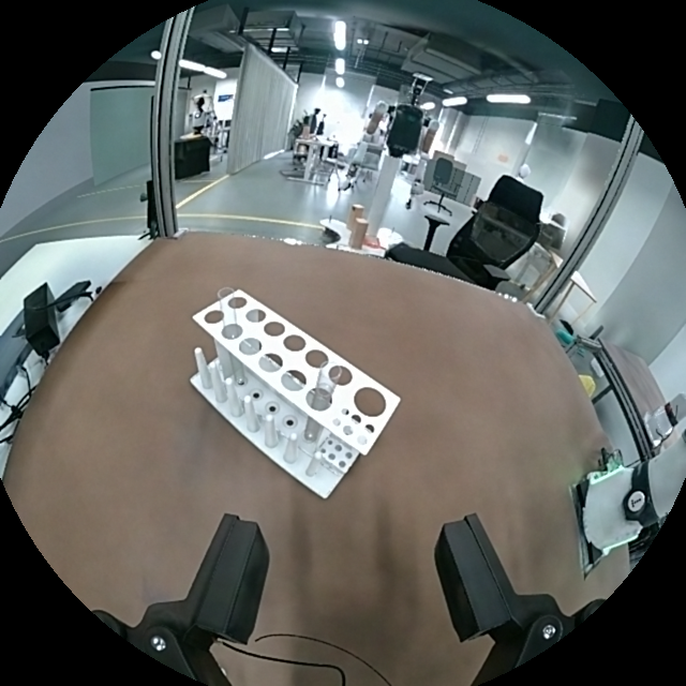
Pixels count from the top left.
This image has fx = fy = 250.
is the clear test tube at (330, 369) behind the white rack at (333, 451) depth-wise
no
Length of the straight line joining the white rack at (333, 451) and point (404, 513) in millimetres?
114 millimeters
i need the depth for point (404, 513)
Use millimetres.
240 millimeters
Out of point (313, 341) and point (440, 557), which one is the farther away?
point (313, 341)
